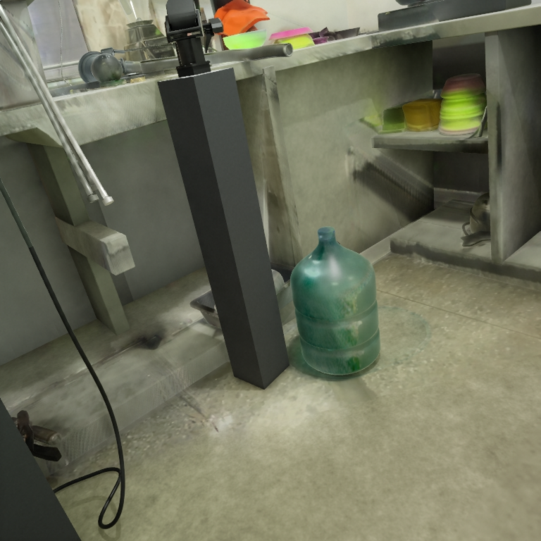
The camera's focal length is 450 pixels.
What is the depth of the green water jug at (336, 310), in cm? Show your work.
Real size ≈ 44.1 cm
Edge pixels: (327, 239), (345, 374)
Apparent size = √((345 − 327)² + (374 − 239)²) = 136 px
Depth = focal length × real size / apparent size = 450 × 44.1 / 136 = 145.9 cm
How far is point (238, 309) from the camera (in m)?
1.378
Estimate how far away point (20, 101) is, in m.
1.077
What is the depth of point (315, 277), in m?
1.366
